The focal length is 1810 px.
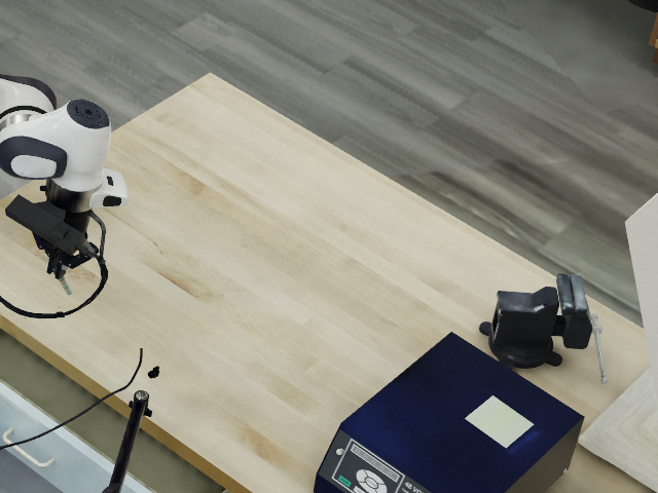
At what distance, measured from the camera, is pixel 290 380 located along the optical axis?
3.17 m

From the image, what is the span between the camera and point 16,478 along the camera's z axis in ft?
11.38

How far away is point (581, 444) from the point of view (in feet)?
10.26

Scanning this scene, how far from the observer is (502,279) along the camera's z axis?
3.43 meters

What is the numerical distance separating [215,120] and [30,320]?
69.2cm

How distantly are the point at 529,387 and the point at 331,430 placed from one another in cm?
34.9

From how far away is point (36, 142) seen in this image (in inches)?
110.12

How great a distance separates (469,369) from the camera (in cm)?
303.5

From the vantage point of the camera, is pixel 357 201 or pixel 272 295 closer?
pixel 272 295

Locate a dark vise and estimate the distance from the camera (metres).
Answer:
[520,324], 3.231 metres

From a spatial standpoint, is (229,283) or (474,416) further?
(229,283)

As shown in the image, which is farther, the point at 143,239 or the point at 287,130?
the point at 287,130

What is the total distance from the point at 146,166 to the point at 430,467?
3.303 feet

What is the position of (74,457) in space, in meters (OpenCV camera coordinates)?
(-0.433, 0.360, 3.077)

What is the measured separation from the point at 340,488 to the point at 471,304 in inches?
23.28

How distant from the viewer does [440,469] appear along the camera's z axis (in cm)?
285.9

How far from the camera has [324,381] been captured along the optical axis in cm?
317.7

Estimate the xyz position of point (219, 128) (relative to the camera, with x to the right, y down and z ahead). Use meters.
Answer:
(-0.223, -0.239, 3.674)
